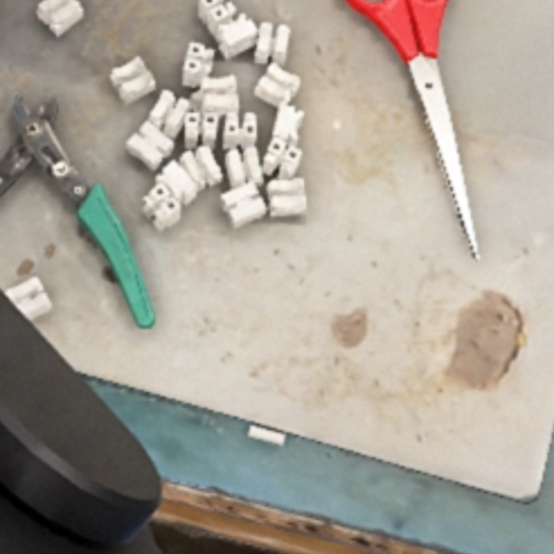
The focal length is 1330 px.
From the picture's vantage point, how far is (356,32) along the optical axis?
2.518 feet

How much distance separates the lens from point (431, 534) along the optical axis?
0.682m

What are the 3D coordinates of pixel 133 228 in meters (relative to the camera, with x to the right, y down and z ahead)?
(-0.077, -0.026, 0.717)

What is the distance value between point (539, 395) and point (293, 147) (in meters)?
0.186

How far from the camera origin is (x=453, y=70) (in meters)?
0.766

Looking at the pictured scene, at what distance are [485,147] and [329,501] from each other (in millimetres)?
220

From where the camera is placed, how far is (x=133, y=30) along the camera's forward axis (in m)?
0.754

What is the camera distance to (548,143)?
757 millimetres

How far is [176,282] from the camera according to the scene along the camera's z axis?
71.0 cm

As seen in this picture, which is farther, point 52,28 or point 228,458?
point 52,28

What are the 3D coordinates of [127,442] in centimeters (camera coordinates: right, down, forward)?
(-5.0, 5.5, 43.9)

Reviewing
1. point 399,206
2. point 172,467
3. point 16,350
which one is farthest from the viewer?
point 399,206

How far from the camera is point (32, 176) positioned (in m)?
0.721

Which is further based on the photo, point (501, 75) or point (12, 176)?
point (501, 75)

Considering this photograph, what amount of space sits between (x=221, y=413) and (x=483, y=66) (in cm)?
25.3

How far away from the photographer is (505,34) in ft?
2.547

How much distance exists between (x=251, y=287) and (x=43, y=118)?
5.74 inches
